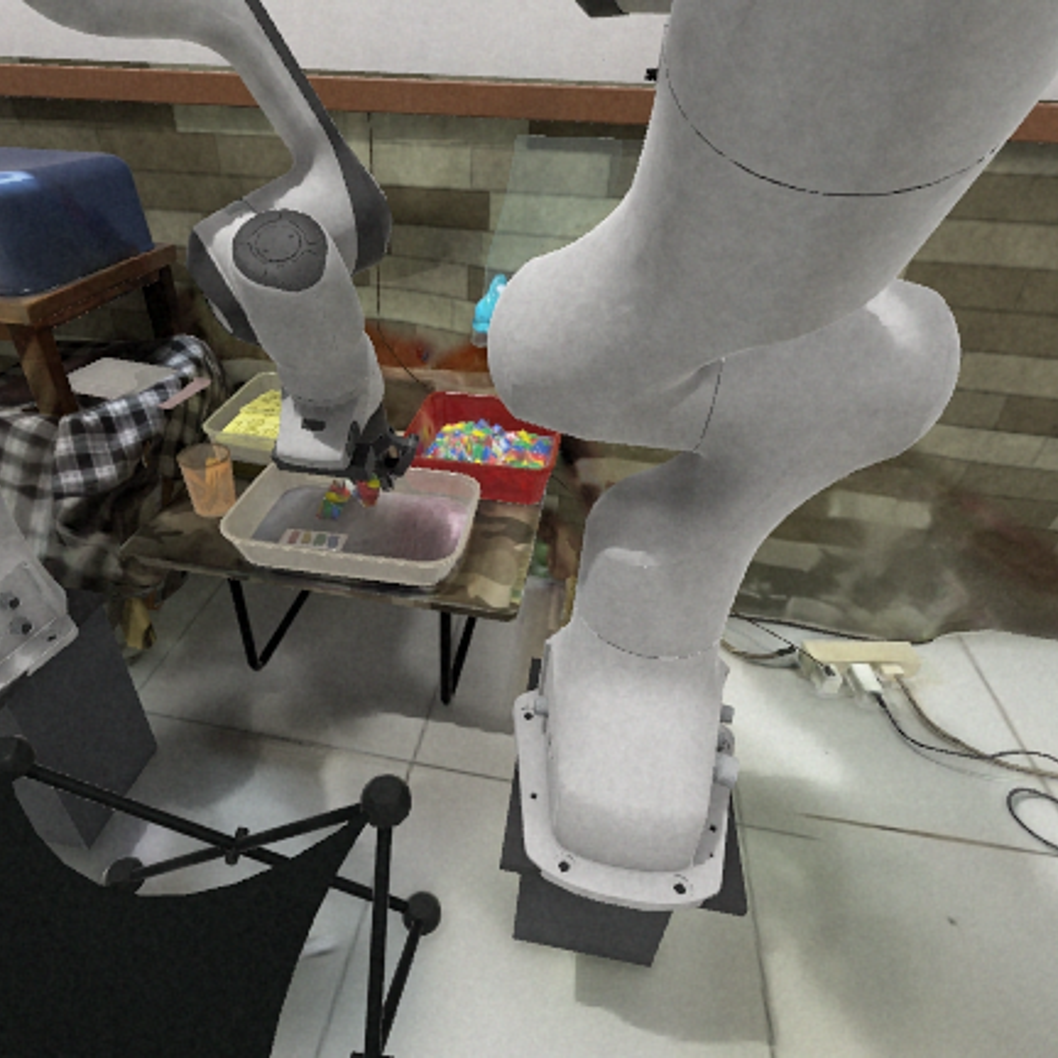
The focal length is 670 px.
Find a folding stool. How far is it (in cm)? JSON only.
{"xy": [233, 953], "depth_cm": 46.3}
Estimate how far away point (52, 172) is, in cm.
73.8
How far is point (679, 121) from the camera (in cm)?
21.1
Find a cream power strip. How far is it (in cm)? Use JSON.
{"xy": [826, 684], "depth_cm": 95.2}
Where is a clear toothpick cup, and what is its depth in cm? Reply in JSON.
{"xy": [211, 495], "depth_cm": 80.8}
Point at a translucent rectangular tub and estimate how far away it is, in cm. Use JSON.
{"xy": [251, 508], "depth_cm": 79.9}
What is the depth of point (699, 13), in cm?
18.3
